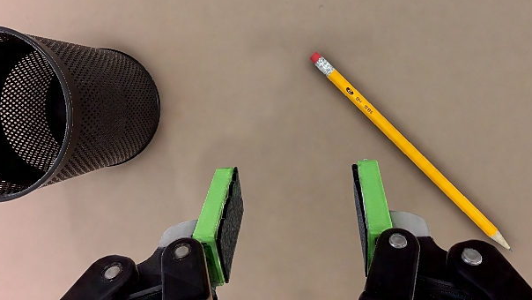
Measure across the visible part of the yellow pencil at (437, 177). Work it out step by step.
True size ≈ 18.3 cm
Endpoints: (312, 55), (512, 251)
Apparent size = sqrt((512 - 312)^2 + (251 - 55)^2) = 280 px
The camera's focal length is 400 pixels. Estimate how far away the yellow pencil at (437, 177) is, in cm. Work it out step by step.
Depth = focal length * true size / apparent size = 400 * 18.3 / 280 = 26.1 cm
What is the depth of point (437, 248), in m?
0.115
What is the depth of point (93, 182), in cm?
28.4
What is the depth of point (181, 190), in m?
0.279
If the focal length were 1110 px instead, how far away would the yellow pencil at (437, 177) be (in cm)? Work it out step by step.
Depth = focal length * true size / apparent size = 1110 * 18.3 / 280 = 72.5 cm
